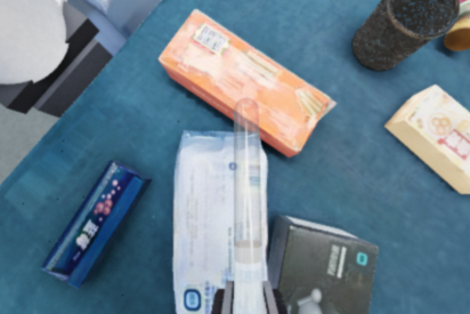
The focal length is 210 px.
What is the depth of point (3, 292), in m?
0.289
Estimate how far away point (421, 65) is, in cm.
33.5
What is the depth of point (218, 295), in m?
0.145
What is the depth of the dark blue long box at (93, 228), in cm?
26.6
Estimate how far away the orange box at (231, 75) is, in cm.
27.5
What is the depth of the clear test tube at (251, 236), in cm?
14.8
